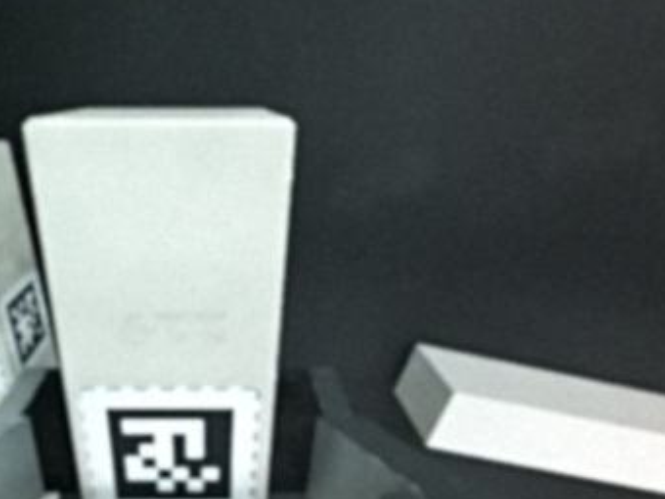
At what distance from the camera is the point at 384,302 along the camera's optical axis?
6.21 inches

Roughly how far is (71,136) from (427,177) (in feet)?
0.373

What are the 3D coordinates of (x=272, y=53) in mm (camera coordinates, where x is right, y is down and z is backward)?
(-19, -50, -127)

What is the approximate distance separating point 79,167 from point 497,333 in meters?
0.152

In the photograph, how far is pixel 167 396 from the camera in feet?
0.199

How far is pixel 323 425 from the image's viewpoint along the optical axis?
72 millimetres

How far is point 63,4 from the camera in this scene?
0.109 meters

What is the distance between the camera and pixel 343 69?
13.3 centimetres

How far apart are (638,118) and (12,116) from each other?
17.2cm

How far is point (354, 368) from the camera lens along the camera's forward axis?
16.3 cm

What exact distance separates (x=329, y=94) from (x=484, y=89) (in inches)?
1.62

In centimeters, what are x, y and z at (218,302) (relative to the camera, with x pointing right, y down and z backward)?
(-1.6, 0.7, -5.9)

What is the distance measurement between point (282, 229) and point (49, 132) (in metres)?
0.030

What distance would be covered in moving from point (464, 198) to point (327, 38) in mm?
61

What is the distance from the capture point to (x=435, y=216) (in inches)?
6.00

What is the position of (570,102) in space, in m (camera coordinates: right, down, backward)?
(0.057, -0.037, -0.152)

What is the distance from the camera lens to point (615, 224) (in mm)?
167

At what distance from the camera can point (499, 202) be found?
0.156m
